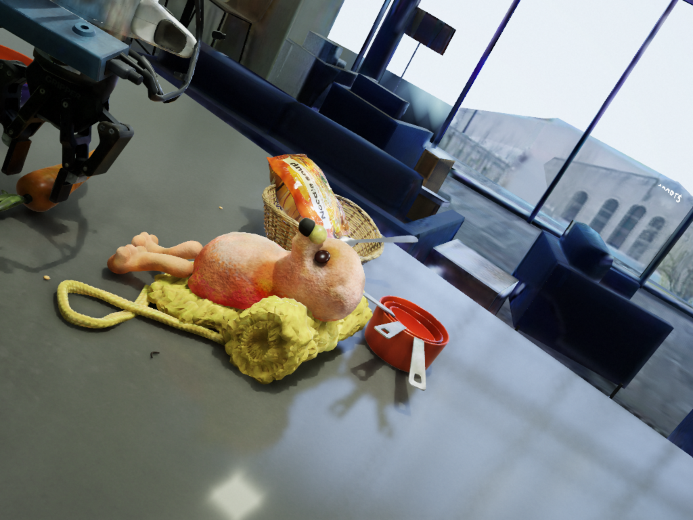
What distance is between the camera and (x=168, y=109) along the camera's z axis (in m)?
1.171

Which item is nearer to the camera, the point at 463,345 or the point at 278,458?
the point at 278,458

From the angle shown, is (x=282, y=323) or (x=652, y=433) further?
(x=652, y=433)

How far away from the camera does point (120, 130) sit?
1.879 feet

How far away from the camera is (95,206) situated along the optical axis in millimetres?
701

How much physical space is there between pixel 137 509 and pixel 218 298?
0.738 feet

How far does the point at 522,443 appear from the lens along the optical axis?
2.293 ft

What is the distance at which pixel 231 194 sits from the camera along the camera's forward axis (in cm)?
94.0

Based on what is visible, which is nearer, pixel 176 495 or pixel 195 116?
pixel 176 495

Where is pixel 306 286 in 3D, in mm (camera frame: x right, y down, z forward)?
(-37, 24, 568)

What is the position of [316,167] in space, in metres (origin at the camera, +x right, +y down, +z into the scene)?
(-0.042, -0.130, 0.874)

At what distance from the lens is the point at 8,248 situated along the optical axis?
0.555 meters

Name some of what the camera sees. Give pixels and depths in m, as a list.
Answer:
- yellow knitted cloth (278, 323): 0.545 m
- red measuring cups (393, 351): 0.700 m
- metal utensil (400, 239): 0.875 m

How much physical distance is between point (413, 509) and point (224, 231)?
1.447ft

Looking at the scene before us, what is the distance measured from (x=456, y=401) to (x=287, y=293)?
0.257 meters

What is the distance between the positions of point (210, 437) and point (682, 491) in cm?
64.1

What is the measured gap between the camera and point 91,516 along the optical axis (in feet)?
1.203

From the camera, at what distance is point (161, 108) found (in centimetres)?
115.1
